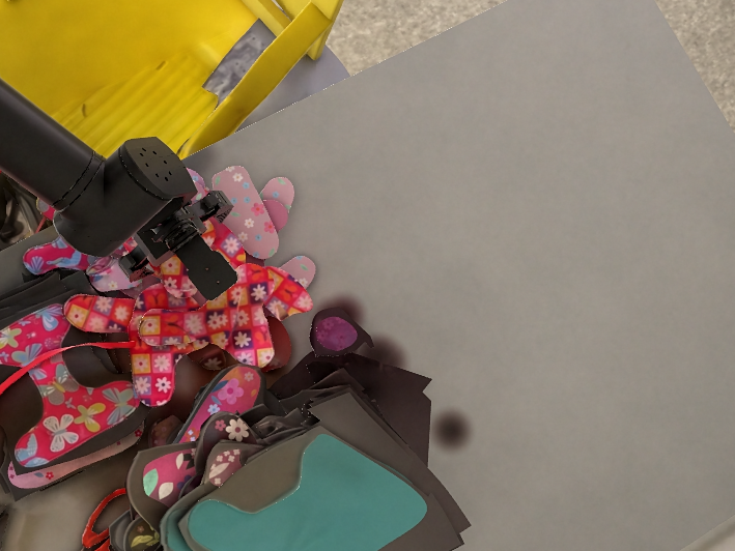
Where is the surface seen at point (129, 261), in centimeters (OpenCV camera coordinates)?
(-29.8, -1.7, 136.5)

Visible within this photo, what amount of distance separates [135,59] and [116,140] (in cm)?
14.9

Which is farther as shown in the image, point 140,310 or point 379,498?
point 140,310

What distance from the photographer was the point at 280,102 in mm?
1898

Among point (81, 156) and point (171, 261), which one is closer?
point (81, 156)

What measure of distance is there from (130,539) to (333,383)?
13.10 inches

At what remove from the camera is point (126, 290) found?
1529mm

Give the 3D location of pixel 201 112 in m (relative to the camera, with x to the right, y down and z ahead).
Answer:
(-0.287, -0.282, 1.887)

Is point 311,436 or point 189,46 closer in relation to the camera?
point 311,436

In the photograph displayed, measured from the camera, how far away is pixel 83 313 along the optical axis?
1.494 meters

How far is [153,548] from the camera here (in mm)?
1386

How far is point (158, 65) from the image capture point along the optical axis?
1890 millimetres

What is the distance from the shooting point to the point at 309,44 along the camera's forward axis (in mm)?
1761

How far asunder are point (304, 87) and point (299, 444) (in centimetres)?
75.8

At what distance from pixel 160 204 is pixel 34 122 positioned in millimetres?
149

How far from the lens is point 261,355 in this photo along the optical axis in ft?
4.878

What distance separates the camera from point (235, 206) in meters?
1.537
